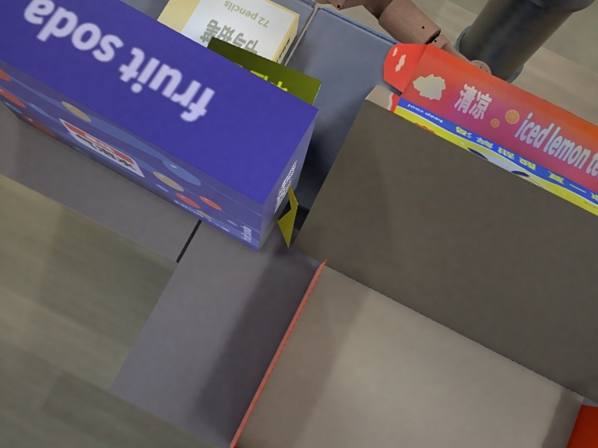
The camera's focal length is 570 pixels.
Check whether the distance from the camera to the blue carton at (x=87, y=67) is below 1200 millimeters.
yes

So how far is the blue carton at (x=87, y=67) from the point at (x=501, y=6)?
940 millimeters

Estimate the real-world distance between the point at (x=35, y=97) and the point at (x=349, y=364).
495 millimeters

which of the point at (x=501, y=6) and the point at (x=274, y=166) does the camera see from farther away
the point at (x=501, y=6)

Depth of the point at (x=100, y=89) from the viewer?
532 millimeters

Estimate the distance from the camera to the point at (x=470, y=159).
599 millimeters

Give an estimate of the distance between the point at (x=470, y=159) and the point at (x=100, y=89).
378 millimeters

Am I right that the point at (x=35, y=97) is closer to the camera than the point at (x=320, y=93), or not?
yes

